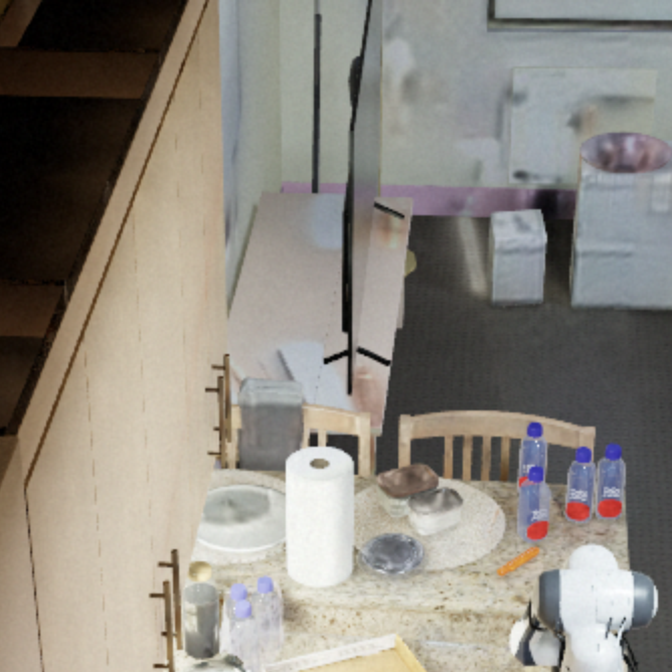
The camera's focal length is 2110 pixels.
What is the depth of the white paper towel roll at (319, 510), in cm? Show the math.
True size ≈ 31.6 cm
Edge pixels: (319, 446), (319, 586)
Apparent size = 586 - 446 = 140 px
Depth = focal length * true size / apparent size = 2110 * 31.6 / 140 = 476.3 cm
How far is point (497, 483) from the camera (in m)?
5.028
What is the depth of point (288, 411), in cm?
516.1
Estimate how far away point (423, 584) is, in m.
4.709
